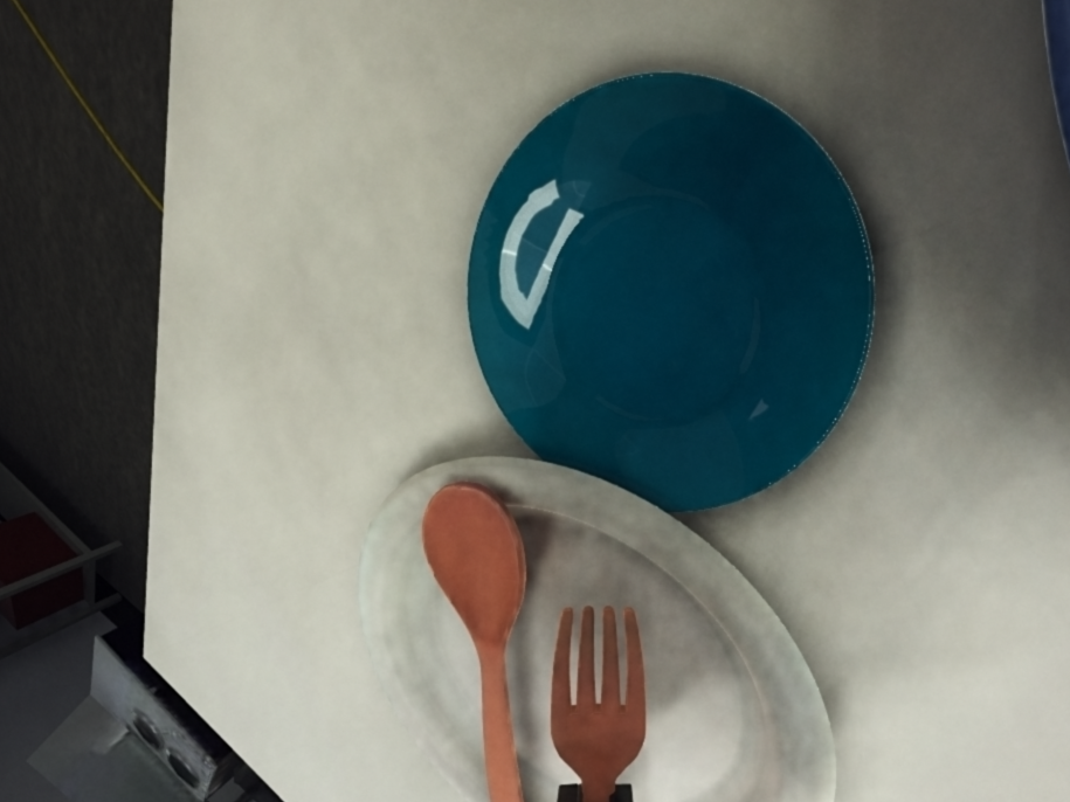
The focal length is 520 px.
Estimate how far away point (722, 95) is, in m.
0.100
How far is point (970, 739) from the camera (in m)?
0.137
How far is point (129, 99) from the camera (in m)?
1.278
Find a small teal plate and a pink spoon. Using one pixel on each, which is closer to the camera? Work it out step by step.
Small teal plate: pixel (698, 382), depth ≈ 13.1 cm
Pink spoon: pixel (480, 595), depth ≈ 16.8 cm
Compare the depths: 13.1 < 16.8
Closer: small teal plate
